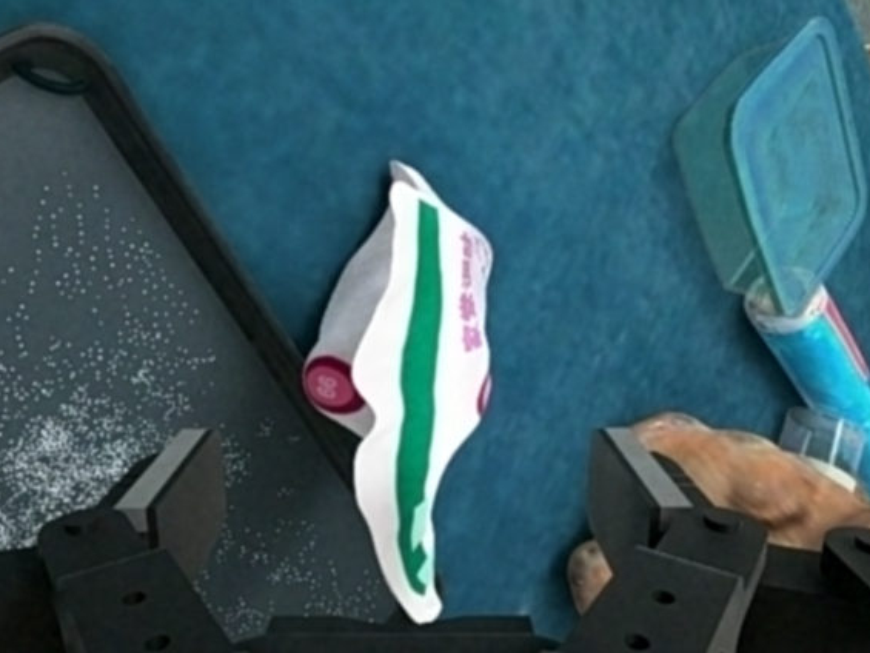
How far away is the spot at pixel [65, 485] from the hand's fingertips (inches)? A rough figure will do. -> 6 inches
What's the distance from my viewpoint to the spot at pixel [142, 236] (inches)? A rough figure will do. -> 10 inches
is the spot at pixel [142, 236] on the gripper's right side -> no
